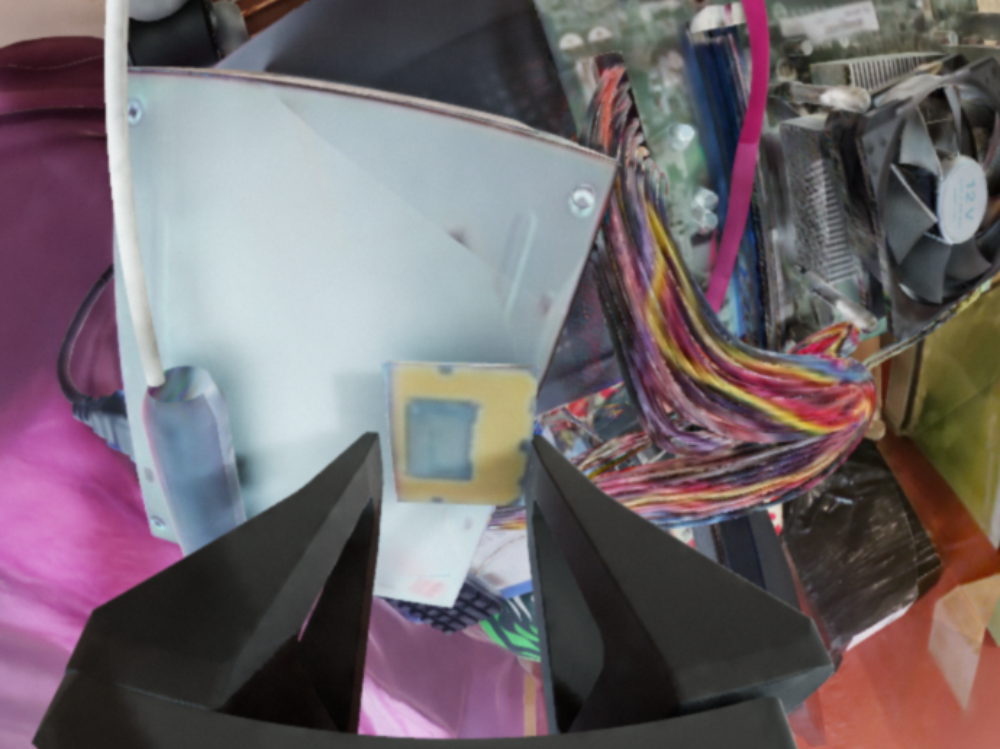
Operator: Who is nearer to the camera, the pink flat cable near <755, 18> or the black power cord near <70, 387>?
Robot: Of the pink flat cable near <755, 18> and the black power cord near <70, 387>, the one in front from the camera's view is the pink flat cable.
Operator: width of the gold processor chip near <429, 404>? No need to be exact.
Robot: To grasp the gold processor chip near <429, 404>, the gripper must open about 3 cm.
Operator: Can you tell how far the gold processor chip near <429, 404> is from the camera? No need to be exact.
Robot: The gold processor chip near <429, 404> appears at a camera distance of 10 cm.
